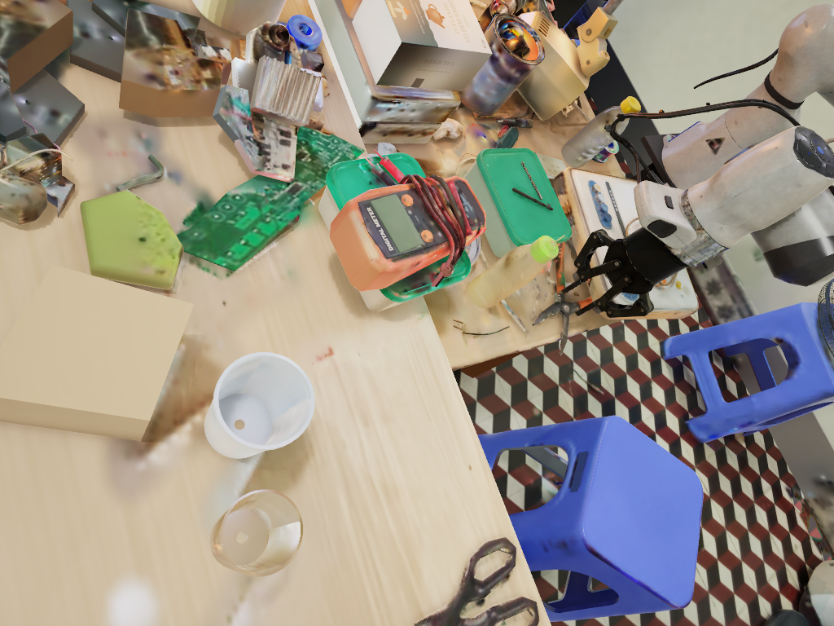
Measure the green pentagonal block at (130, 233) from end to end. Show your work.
Physical size ≈ 8.7 cm
Edge pixels: (122, 281), (137, 195)
Size in pixels = √((137 − 122)² + (281 − 195)²) = 87 px
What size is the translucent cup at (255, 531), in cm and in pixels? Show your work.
Physical size ≈ 6.3 cm
Edge pixels: (230, 506), (288, 564)
Size in pixels = √((288 − 230)² + (564 − 506)²) = 82 px
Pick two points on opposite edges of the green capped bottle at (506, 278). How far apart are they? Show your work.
Physical size ≈ 4.8 cm
Edge pixels: (495, 262), (515, 291)
Size in pixels = √((515 − 495)² + (291 − 262)²) = 35 px
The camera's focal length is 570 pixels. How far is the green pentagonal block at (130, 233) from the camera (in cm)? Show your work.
Distance from the camera = focal length × physical size / size in pixels = 570 × 8.7 / 87 = 57.0 cm
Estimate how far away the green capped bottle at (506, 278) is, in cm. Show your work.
Distance from the camera = focal length × physical size / size in pixels = 570 × 4.8 / 35 = 78.2 cm
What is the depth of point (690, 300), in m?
1.046
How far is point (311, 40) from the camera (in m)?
0.749
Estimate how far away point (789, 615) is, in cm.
171.0
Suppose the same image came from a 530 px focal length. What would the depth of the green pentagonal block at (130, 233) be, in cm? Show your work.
Distance from the camera = focal length × physical size / size in pixels = 530 × 8.7 / 87 = 53.0 cm
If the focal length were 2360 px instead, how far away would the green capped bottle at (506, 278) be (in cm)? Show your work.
Distance from the camera = focal length × physical size / size in pixels = 2360 × 4.8 / 35 = 323.7 cm
